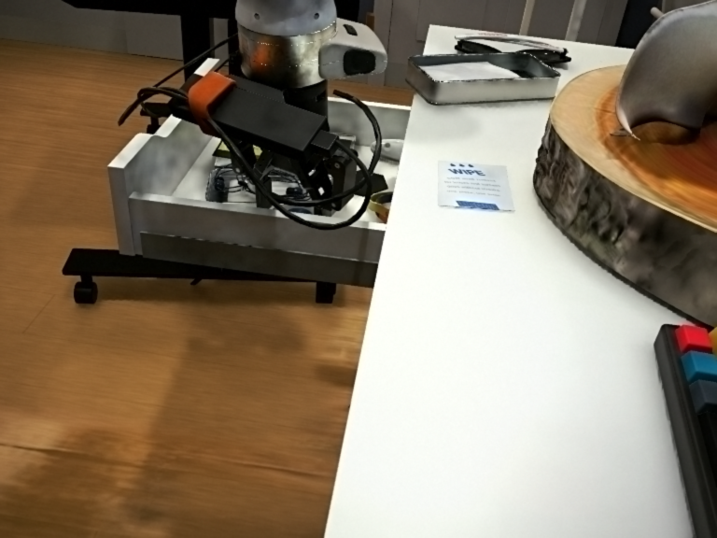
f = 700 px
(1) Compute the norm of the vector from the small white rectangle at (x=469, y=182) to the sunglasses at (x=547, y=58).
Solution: approx. 364 mm
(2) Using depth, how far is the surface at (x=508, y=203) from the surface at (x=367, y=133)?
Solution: approx. 430 mm
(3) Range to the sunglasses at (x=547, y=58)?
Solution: approx. 858 mm
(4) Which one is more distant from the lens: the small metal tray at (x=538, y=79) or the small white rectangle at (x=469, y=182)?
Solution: the small metal tray
